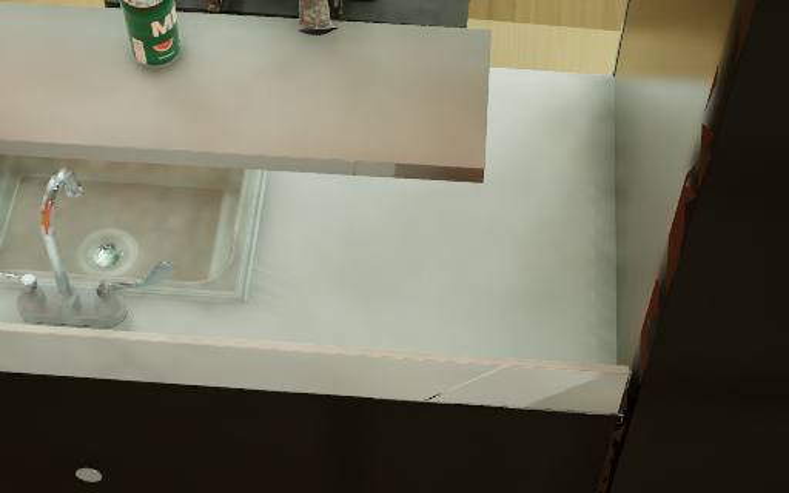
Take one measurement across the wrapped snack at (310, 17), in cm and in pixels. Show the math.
Actual span ≈ 3.4 cm
Opposite edges: (298, 17), (329, 17)
Span in the image = 329 - 298 = 31 px
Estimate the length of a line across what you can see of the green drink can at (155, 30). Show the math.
Actual span ≈ 5.6 cm
Opposite edges: (128, 35), (178, 26)
Span in the image = √((178 - 128)² + (35 - 26)²) = 51 px
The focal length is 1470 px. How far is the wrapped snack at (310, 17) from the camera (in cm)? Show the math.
Depth = focal length × actual span / span in the image = 1470 × 3.4 / 31 = 161.2 cm
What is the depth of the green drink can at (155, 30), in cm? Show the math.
Depth = focal length × actual span / span in the image = 1470 × 5.6 / 51 = 161.4 cm
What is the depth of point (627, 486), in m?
2.13
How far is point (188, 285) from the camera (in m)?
2.08
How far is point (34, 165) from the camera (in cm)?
233.8
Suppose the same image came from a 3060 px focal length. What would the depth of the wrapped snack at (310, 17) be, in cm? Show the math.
Depth = focal length × actual span / span in the image = 3060 × 3.4 / 31 = 335.6 cm
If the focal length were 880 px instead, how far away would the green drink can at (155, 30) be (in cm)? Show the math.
Depth = focal length × actual span / span in the image = 880 × 5.6 / 51 = 96.6 cm
